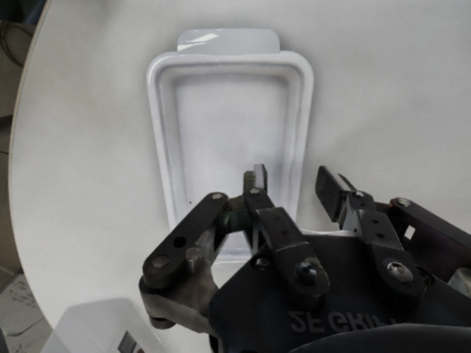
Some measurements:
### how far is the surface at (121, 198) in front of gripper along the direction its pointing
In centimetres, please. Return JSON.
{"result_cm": 2.0}

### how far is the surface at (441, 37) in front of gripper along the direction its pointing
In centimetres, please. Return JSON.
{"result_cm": 1.9}

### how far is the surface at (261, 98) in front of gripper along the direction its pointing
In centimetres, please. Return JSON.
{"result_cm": 1.6}

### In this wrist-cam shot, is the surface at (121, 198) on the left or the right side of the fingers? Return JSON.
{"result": "left"}

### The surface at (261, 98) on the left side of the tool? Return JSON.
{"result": true}

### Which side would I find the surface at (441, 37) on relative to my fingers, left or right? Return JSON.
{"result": "right"}

